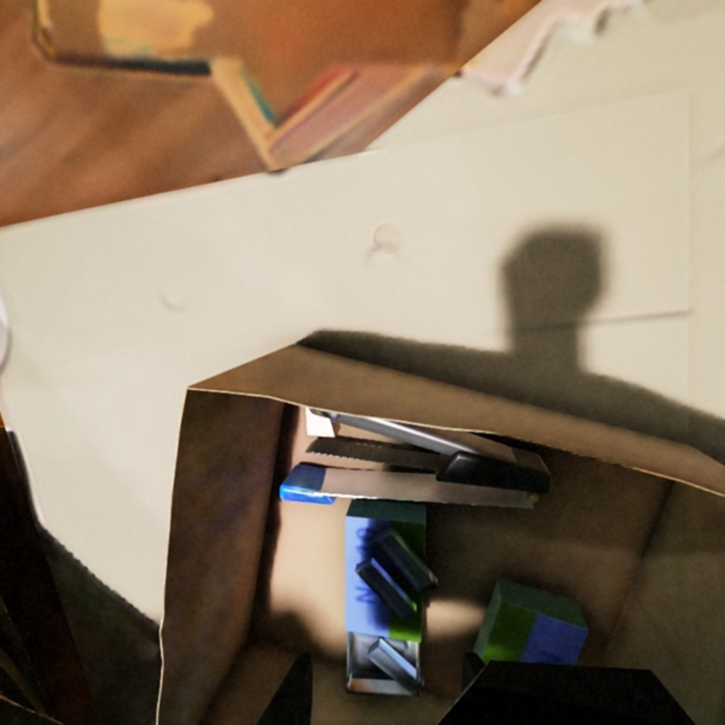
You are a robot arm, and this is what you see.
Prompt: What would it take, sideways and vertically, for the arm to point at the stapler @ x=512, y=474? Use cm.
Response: right by 4.3, up by 3.8

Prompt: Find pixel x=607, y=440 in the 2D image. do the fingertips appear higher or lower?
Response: Lower.

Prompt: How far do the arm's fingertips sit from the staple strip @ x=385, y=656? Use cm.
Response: 6.9

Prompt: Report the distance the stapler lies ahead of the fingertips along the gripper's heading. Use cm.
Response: 3.7

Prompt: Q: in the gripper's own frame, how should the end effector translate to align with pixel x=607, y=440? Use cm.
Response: right by 6.0, up by 5.9

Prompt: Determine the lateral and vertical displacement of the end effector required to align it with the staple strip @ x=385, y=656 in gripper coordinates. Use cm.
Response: right by 0.3, down by 4.8

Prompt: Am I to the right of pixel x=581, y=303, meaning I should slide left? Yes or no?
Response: No.

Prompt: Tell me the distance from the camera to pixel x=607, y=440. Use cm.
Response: 11.4

